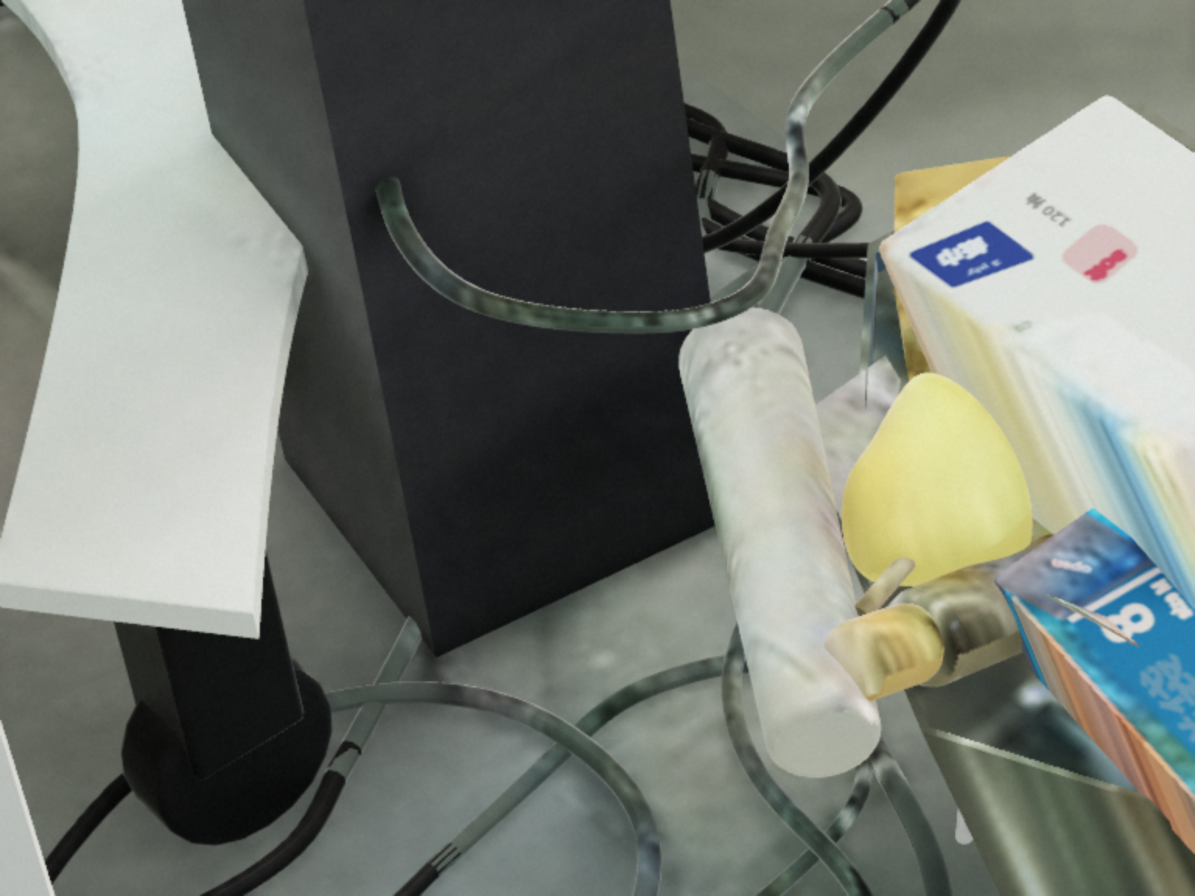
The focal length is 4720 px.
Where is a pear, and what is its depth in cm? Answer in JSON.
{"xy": [926, 442], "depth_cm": 160.8}
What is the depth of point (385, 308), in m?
1.76
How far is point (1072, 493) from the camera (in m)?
1.62
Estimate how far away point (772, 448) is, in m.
1.63
